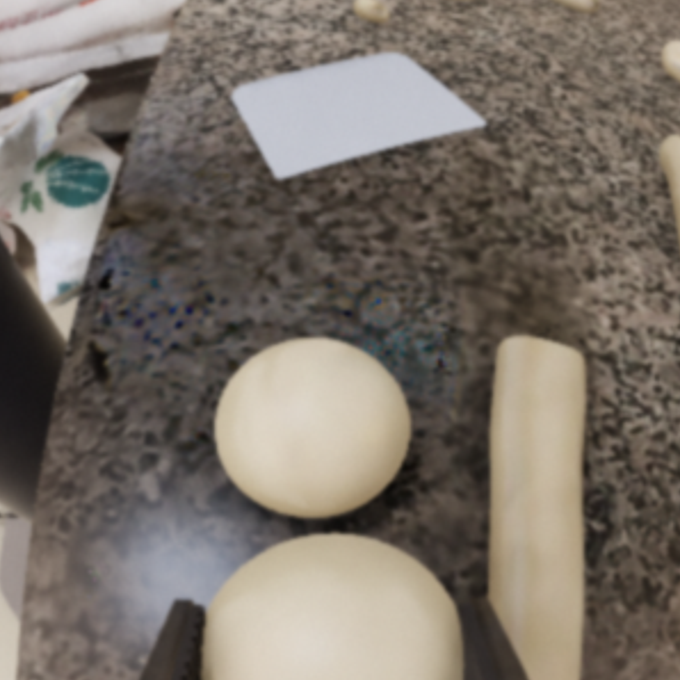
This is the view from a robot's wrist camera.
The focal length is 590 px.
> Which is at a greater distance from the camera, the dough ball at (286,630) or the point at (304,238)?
The point at (304,238)
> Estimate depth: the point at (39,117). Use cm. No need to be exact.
95 cm
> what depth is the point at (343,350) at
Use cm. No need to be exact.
20 cm
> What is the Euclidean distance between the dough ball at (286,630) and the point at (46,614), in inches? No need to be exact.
5 in
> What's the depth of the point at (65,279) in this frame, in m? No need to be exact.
1.17 m
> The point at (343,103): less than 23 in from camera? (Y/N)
Y
